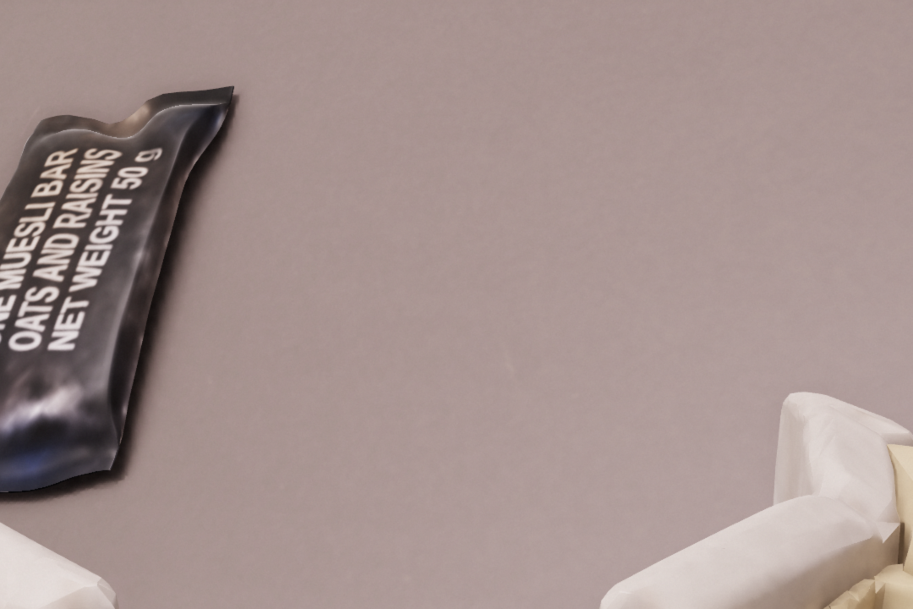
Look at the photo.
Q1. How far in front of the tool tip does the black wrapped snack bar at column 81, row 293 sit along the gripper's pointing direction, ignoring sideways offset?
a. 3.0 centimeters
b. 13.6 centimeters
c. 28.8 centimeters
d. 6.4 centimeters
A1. b

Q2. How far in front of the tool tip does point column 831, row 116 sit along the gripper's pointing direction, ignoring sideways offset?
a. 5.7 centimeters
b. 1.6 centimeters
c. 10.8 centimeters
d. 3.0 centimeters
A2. c

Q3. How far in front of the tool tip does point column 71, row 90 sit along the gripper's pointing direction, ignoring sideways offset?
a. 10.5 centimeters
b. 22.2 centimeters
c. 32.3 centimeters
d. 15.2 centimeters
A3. b

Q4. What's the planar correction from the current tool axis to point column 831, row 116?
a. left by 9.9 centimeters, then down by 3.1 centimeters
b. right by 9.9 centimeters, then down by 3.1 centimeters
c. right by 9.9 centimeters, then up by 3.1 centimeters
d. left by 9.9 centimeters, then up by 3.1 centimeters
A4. c

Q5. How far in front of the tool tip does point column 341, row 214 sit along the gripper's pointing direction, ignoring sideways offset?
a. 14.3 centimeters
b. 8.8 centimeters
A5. a

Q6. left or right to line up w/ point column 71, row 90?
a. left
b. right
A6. a

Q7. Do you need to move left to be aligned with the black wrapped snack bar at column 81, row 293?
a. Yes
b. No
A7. a

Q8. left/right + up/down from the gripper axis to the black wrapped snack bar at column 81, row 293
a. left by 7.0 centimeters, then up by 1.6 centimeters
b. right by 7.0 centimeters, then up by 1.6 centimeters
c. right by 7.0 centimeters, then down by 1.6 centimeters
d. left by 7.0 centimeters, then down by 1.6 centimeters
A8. d

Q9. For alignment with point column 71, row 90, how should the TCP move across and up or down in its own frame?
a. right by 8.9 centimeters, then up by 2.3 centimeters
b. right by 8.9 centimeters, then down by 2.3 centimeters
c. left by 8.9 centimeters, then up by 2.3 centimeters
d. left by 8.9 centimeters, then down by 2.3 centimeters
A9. c

